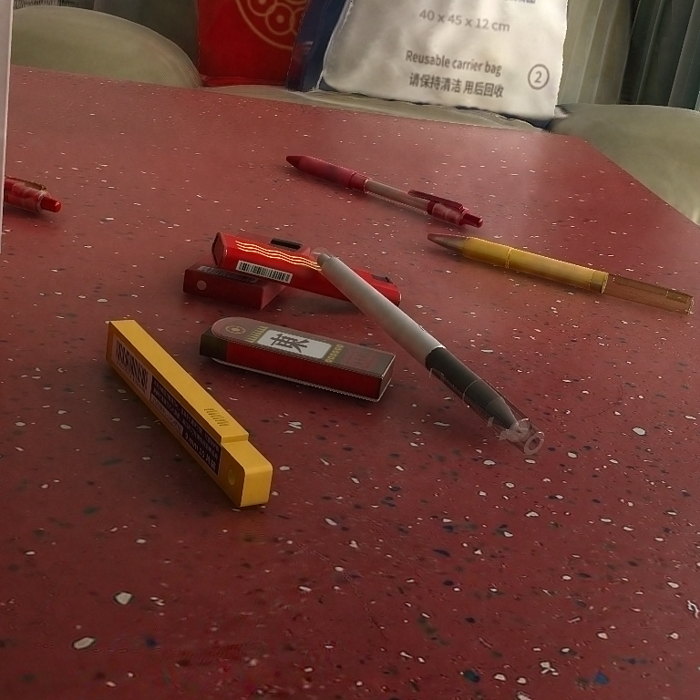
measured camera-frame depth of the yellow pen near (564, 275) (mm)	550
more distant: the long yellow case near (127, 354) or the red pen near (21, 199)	red pen
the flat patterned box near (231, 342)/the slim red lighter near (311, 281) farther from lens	slim red lighter
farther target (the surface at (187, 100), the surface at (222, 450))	surface at (187, 100)
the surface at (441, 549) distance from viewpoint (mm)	301
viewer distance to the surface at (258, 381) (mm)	386
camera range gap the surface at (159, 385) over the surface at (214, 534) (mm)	52
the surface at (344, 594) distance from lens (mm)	273
